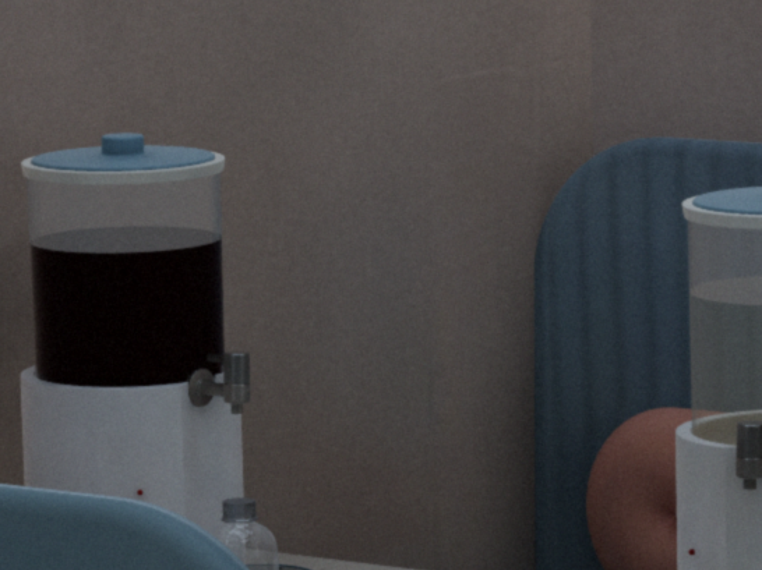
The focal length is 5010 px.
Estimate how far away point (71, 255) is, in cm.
466.8
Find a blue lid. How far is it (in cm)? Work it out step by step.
Location: (112, 160)
Edges: (27, 158), (224, 158)
Size in pixels = 224 − 27 = 197 px
Physical size ≈ 18.5 cm
Depth = focal length × physical size / size in pixels = 5010 × 18.5 / 197 = 470.5 cm
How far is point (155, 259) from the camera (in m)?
4.666
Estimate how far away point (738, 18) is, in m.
5.593
